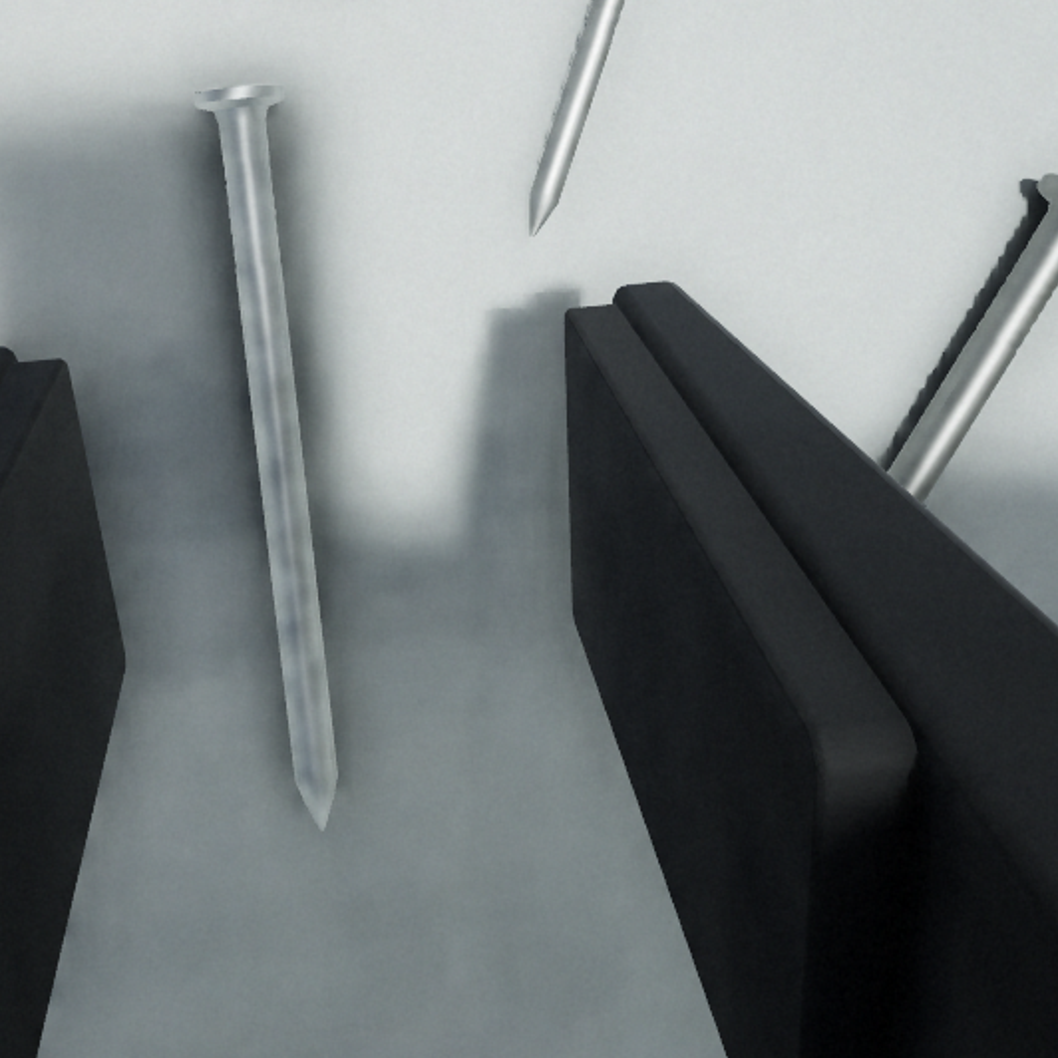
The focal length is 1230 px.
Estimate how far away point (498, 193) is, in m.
0.094
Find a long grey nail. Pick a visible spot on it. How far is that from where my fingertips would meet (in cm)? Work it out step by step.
Where the fingertips would meet: pixel (333, 493), depth ~ 7.8 cm
Long grey nail: pixel (259, 331), depth ~ 9.1 cm
Ahead = object depth - fingertip depth = 9.1 - 7.8 = 1.3 cm
Right of the fingertips ~ -0.6 cm
Down from the fingertips ~ -1.1 cm
Distance = sqrt(ahead**2 + right**2 + down**2) = sqrt(1.3**2 + (-0.6)**2 + (-1.1)**2) = 1.8 cm
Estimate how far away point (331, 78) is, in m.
0.093
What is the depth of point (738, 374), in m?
0.061
